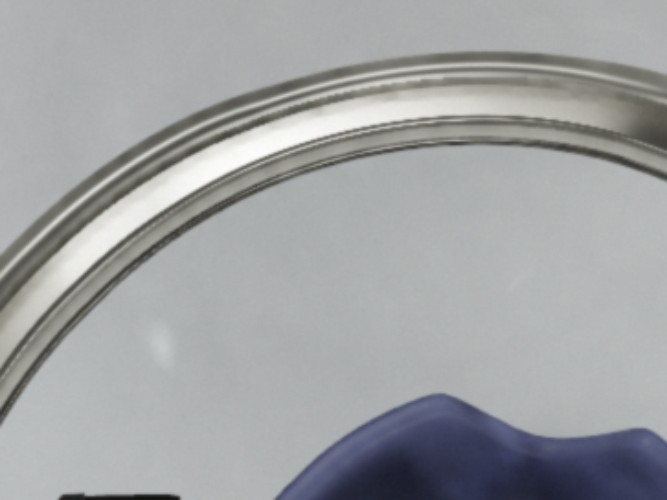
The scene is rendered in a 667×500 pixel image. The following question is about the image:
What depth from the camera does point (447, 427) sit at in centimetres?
15.6

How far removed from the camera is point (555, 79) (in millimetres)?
210

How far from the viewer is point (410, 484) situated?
0.521 ft

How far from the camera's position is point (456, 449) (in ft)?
0.519

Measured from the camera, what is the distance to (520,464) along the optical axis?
16.1 centimetres

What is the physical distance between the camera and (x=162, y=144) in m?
0.213

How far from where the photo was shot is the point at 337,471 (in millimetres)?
155

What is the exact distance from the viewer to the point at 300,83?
214 millimetres

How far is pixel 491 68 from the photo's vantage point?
0.211 m
